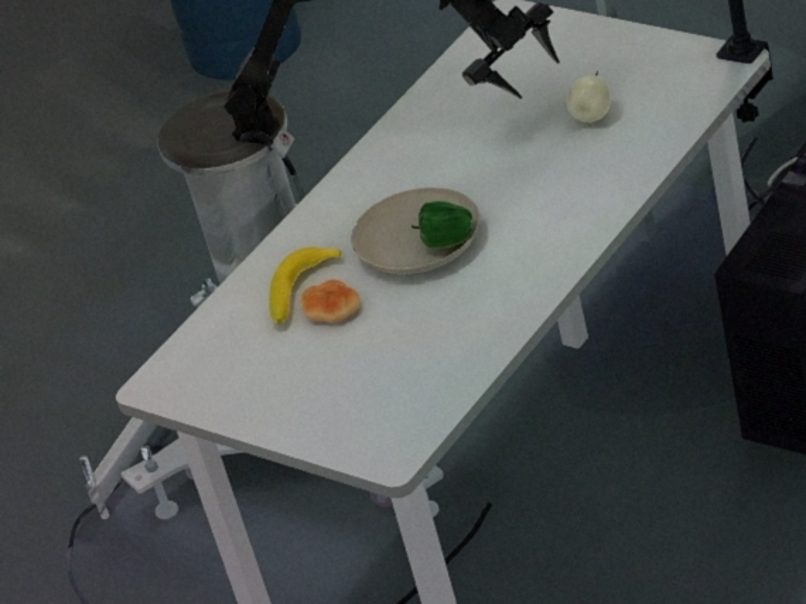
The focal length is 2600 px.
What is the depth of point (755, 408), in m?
4.855
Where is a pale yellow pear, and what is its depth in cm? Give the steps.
Location: (594, 99)
Edge pixels: (568, 109), (609, 89)
Span in pixels = sqrt((609 - 568)^2 + (109 - 89)^2) = 46 px
Real span: about 7.9 cm
Depth = focal length * real span / span in pixels = 2600 * 7.9 / 46 = 446.5 cm
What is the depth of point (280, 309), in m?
4.234
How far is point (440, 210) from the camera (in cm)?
430.6
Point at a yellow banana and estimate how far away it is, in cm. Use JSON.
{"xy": [279, 285], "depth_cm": 427.4}
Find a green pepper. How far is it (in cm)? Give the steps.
Location: (457, 222)
Edge pixels: (441, 201), (441, 247)
Span in pixels = 247 - 201 = 46 px
Real span: about 7.8 cm
Depth = focal length * real span / span in pixels = 2600 * 7.8 / 46 = 440.9 cm
